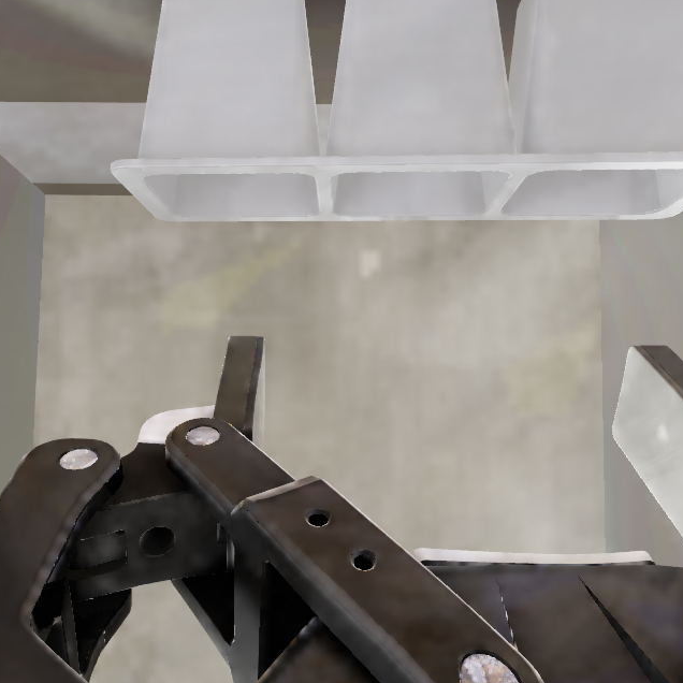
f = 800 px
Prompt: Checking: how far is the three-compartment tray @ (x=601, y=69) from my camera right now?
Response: 17.7 cm.

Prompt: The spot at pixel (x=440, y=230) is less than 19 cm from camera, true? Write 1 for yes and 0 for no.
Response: 0

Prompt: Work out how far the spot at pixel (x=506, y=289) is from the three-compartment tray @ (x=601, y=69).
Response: 23.3 cm.

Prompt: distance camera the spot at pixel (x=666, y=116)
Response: 17.5 cm.

